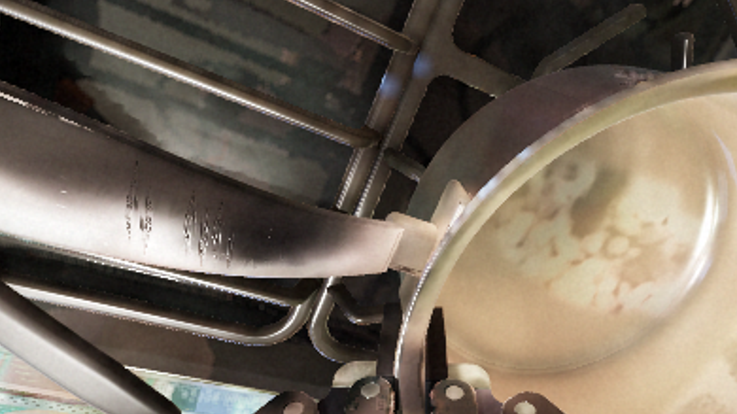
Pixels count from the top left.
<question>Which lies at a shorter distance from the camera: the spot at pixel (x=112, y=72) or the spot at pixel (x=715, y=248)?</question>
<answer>Of the spot at pixel (x=112, y=72) and the spot at pixel (x=715, y=248), the camera is closer to the spot at pixel (x=715, y=248).</answer>
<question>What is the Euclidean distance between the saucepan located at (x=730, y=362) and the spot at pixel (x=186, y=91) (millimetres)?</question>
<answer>The actual distance between the saucepan located at (x=730, y=362) and the spot at pixel (x=186, y=91) is close to 331 mm.</answer>
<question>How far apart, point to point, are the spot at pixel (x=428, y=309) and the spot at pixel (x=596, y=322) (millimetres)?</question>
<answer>The distance from the spot at pixel (x=428, y=309) to the spot at pixel (x=596, y=322) is 158 mm.</answer>
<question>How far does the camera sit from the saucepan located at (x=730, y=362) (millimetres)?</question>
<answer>The estimated depth of the saucepan located at (x=730, y=362) from the camera is 196 mm.</answer>
